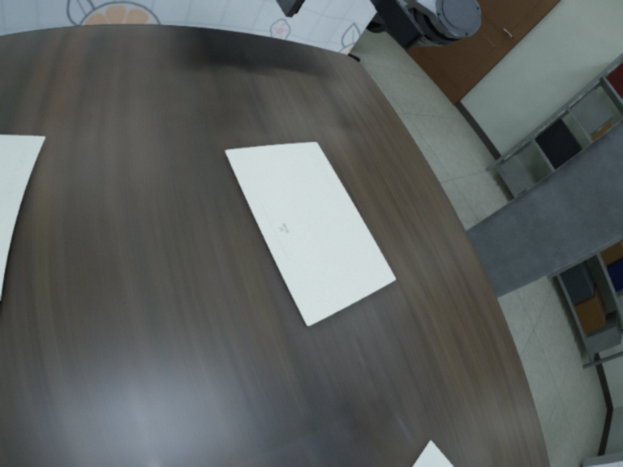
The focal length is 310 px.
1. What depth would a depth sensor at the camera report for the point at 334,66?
384 mm
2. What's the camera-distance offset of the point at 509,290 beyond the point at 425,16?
157 mm
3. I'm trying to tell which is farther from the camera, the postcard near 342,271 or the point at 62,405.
the postcard near 342,271
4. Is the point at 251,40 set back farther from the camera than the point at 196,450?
yes
